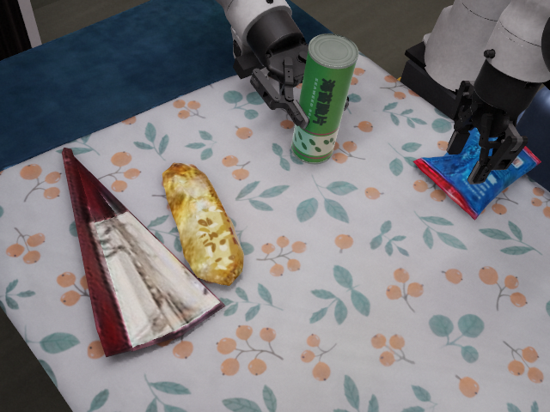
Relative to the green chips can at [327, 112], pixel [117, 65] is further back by 17.4 cm.
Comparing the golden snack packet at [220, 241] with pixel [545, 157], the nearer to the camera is the golden snack packet at [220, 241].
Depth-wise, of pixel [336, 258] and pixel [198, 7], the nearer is pixel [336, 258].
